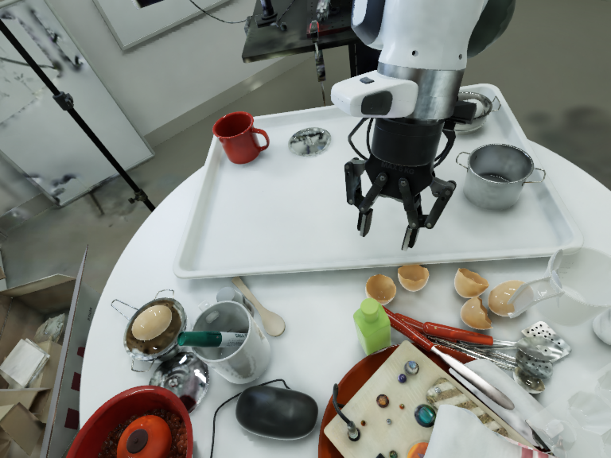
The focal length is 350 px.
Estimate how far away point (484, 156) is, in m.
0.611
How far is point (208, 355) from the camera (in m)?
0.481
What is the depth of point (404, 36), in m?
0.326
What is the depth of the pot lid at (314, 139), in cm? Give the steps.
True span ≈ 9.9 cm
Edges: (288, 148), (330, 134)
Span in pixels = sqrt((330 - 288)^2 + (148 - 134)^2) = 44 px
Depth = focal length * true span / span in pixels = 350 * 9.9 / 44 = 78.8 cm
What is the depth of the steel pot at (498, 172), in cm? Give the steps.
True span ≈ 10.9 cm
Edges: (492, 143), (511, 205)
Span in pixels = sqrt((511 - 492)^2 + (205 - 143)^2) = 65 px
Depth = focal length * true span / span in pixels = 350 * 10.9 / 65 = 58.7 cm
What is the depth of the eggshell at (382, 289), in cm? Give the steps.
True span ≈ 4.5 cm
Edges: (366, 281), (394, 296)
Span in pixels = sqrt((394 - 366)^2 + (296 - 281)^2) = 32 px
Depth = focal length * true span / span in pixels = 350 * 4.5 / 32 = 49.2 cm
